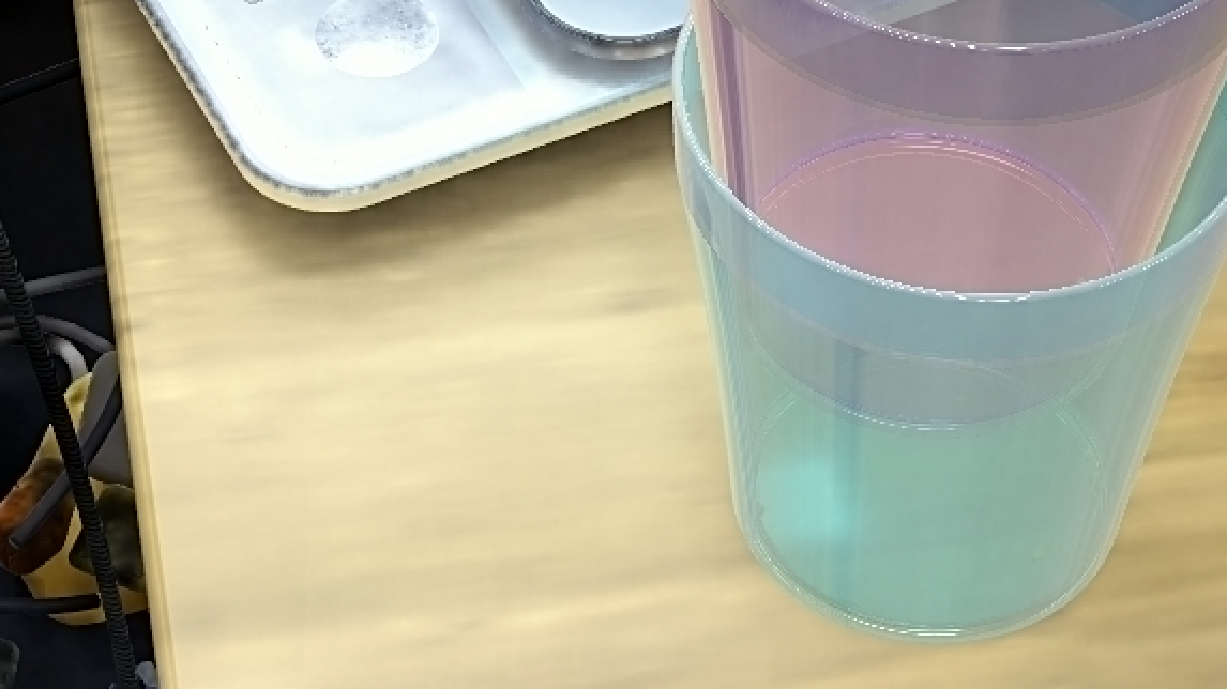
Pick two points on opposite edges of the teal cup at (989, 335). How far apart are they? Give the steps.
Physical size ≈ 6.2 cm
Opposite edges: (707, 321), (1188, 345)
Size in the image = √((1188 − 707)² + (345 − 321)²) = 482 px
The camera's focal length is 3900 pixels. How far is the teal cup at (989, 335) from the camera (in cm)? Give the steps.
Distance = focal length × physical size ÷ size in the image = 3900 × 6.2 ÷ 482 = 50.2 cm
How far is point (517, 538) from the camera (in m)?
0.554
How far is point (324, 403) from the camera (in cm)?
57.0
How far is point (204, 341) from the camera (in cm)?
57.8
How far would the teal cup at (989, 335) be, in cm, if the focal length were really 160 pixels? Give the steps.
Distance = focal length × physical size ÷ size in the image = 160 × 6.2 ÷ 482 = 2.1 cm
